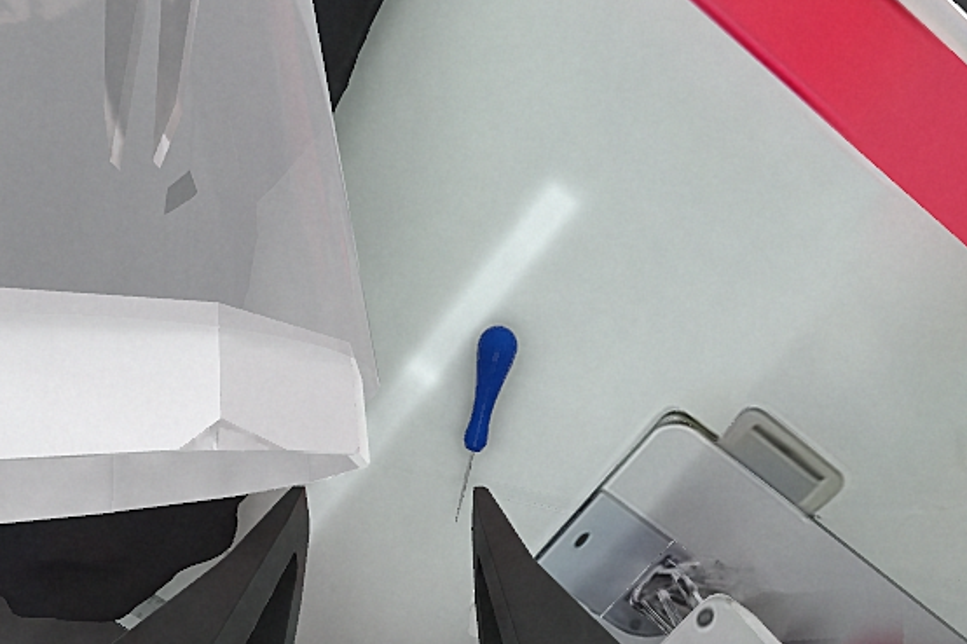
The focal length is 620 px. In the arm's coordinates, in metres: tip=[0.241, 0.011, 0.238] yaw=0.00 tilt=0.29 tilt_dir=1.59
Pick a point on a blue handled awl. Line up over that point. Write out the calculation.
Blue handled awl: pixel (500, 342)
Going straight down, the gripper lands at: (411, 326)
Error right in the picture: about 0.045 m
Error up in the picture: about -0.004 m
Picture right, in the arm's axes = (cos(yaw), sin(yaw)) = (cos(0.00), sin(0.00)) = (1.000, 0.000)
Picture up, in the arm's axes = (-sin(yaw), cos(yaw)) = (0.000, 1.000)
Move = error right * picture right + error up * picture up = 0.045 * (1.000, 0.000) + (-0.004) * (0.000, 1.000) = (0.045, -0.004) m
Target = tip + move = (0.241, 0.011) + (0.045, -0.004) = (0.286, 0.007) m
Length of the move = sqrt(0.045^2 + (-0.004)^2) = 0.045 m
Lined up before the move (within 0.02 m)? 0.045 >= 0.02, so no
